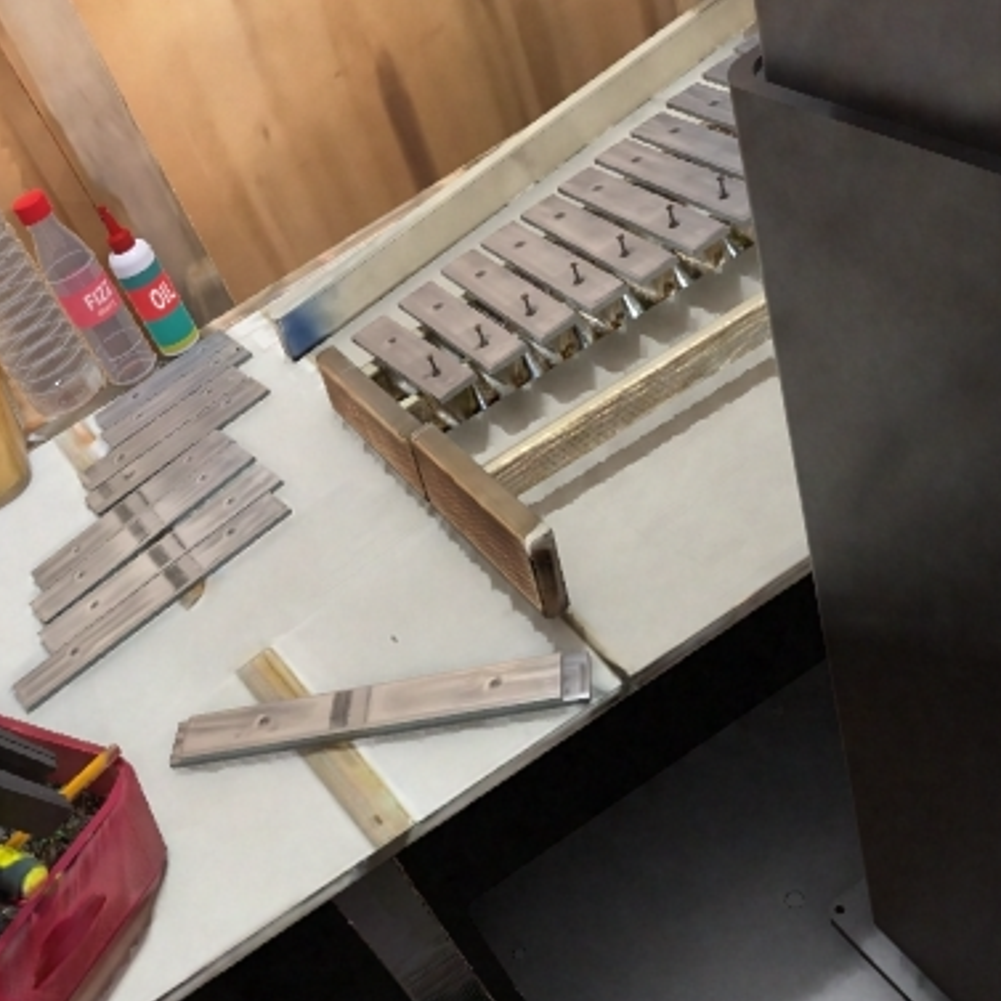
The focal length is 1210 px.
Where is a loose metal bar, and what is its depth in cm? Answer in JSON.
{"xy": [237, 465], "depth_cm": 92.3}
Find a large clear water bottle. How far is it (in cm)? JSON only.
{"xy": [46, 359], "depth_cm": 104.8}
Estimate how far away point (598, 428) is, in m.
0.76
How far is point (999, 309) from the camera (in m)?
0.34
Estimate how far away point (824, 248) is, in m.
0.40
